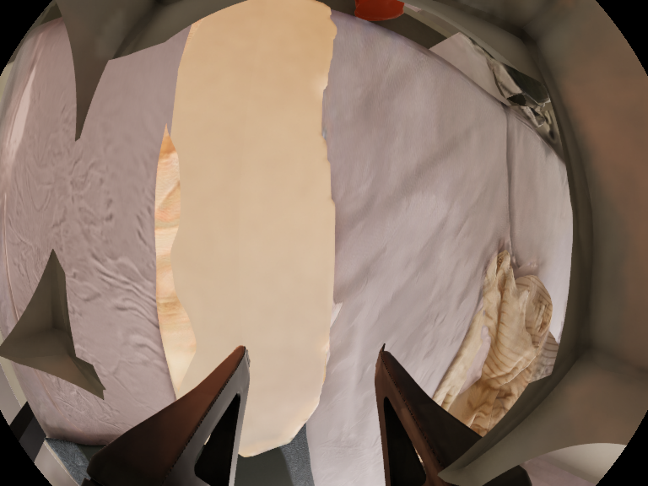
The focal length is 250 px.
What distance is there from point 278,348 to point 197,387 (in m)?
0.178

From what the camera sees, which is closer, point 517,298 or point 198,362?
point 198,362

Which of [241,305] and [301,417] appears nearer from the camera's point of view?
[241,305]

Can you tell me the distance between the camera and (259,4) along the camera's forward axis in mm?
183

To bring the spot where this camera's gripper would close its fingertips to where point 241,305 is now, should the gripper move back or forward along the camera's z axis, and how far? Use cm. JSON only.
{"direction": "forward", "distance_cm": 11.3}

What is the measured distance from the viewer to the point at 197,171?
18.9 cm

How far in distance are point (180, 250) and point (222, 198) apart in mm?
57

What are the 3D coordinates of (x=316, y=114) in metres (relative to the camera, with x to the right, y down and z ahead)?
(-0.007, -0.127, 0.225)

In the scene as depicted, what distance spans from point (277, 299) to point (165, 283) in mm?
103

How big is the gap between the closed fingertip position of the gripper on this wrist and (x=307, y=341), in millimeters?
153

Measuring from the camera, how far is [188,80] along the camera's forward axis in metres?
0.174

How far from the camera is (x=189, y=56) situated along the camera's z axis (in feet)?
0.559

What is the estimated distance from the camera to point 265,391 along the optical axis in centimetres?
22.5

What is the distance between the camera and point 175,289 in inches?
7.46

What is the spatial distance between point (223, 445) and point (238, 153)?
205mm

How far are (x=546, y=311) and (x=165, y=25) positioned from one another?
2.554ft

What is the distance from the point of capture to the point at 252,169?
8.08 inches

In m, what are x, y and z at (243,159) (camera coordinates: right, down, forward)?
(-0.069, -0.072, 0.201)

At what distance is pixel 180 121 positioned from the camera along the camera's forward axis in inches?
7.00

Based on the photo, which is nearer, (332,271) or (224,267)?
(224,267)

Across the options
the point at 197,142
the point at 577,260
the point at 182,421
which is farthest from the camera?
the point at 197,142

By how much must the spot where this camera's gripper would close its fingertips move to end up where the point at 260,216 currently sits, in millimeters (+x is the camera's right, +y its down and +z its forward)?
(-51, -72, 115)

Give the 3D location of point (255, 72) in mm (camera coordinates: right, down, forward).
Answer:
(-65, -163, 195)

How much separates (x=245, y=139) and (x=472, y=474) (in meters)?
0.231

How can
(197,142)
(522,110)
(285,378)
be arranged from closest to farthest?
(197,142) → (285,378) → (522,110)

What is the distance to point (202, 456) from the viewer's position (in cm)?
6.1

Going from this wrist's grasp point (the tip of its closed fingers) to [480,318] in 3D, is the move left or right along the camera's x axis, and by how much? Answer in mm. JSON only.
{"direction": "right", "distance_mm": 321}
